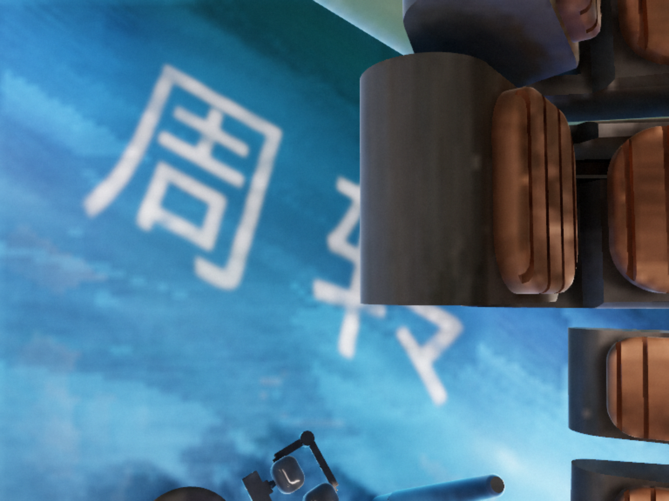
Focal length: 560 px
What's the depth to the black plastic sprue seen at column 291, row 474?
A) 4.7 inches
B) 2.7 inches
A
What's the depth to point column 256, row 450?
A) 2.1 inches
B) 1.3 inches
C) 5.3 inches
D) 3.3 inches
C
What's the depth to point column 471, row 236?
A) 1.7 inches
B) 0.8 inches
A
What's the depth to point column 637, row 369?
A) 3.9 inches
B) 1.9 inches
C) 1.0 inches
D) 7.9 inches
A
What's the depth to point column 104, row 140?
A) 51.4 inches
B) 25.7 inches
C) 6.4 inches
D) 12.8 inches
C
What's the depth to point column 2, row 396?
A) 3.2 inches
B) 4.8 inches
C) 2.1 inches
B
